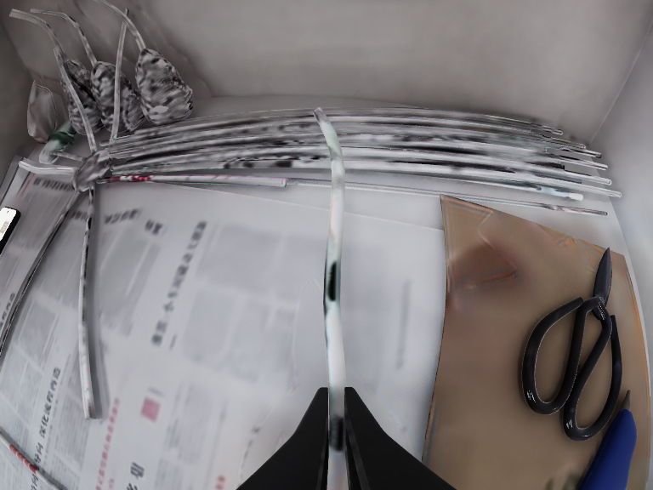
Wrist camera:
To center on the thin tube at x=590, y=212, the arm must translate right.
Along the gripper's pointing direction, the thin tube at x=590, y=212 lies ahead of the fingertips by 13.8 cm.
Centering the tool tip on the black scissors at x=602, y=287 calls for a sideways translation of 20.2 cm to the right.
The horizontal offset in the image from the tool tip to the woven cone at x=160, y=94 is 18.8 cm to the left.
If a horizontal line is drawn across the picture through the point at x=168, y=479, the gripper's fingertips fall above it.
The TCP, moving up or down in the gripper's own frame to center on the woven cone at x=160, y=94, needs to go 16.5 cm up.
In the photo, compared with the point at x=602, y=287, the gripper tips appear lower.
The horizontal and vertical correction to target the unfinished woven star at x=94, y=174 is 25.7 cm to the left and 8.2 cm up.
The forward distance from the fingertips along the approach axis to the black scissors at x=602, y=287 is 6.2 cm.
